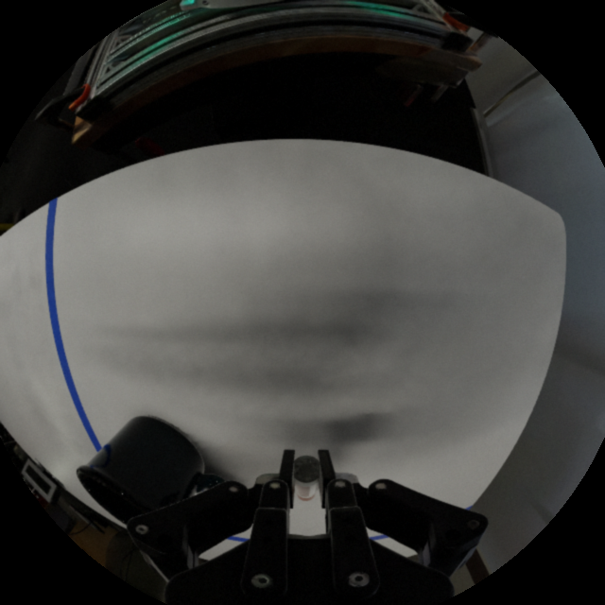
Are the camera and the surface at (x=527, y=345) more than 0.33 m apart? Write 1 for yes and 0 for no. 0
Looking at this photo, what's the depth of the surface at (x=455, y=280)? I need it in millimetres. Approximately 146 mm.
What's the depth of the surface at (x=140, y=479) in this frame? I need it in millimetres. Approximately 98 mm.
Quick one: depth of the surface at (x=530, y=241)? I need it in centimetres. Approximately 13.9 cm.
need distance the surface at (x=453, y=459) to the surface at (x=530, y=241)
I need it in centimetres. Approximately 25.5 cm.
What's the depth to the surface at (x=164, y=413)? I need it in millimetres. Approximately 166 mm.
